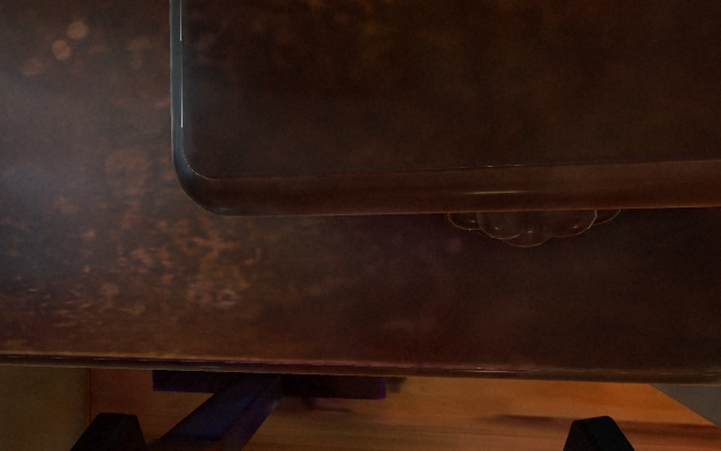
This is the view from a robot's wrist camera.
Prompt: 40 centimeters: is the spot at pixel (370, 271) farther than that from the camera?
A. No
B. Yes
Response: A. No

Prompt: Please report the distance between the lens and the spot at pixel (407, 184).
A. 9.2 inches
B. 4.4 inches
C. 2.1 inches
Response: B. 4.4 inches

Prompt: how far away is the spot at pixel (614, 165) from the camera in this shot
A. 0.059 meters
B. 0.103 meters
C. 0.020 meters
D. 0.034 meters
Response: B. 0.103 meters

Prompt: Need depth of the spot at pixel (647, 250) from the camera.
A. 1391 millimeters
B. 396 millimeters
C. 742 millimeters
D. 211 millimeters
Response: D. 211 millimeters

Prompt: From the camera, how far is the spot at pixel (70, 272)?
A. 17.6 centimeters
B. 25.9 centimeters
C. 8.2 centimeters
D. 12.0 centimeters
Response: B. 25.9 centimeters

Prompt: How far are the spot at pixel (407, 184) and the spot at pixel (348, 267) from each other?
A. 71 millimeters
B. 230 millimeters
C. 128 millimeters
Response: C. 128 millimeters

